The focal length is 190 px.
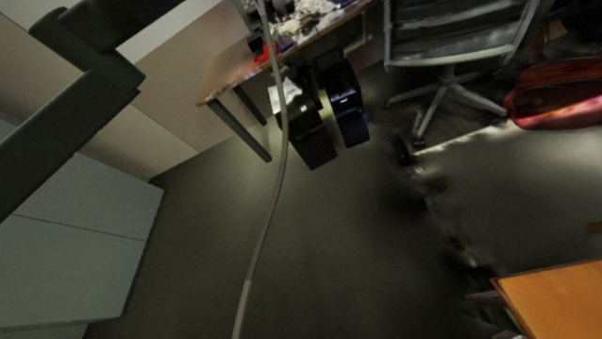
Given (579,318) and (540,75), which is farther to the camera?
(540,75)

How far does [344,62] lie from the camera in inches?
45.62

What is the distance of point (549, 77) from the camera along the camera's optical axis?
0.918 meters

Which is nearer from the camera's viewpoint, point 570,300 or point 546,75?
point 570,300

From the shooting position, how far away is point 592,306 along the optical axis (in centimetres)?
18.7

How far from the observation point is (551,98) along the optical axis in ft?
2.730

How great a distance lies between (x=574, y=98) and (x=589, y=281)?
3.770 feet

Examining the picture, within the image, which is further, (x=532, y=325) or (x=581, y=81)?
(x=581, y=81)

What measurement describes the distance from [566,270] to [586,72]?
136.3 cm

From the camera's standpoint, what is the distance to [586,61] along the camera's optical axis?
2.911 feet

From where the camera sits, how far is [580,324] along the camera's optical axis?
18.5 cm

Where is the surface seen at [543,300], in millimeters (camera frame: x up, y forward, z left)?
(-143, 201, -265)

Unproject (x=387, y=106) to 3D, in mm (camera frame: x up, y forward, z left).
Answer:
(462, 1358, -639)

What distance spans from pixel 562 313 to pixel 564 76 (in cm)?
136.1

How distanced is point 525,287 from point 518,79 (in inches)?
54.14

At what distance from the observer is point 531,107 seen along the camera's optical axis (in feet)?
2.864

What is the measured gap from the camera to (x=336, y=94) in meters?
1.036

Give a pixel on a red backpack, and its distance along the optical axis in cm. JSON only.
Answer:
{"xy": [544, 107], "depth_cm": 84.2}
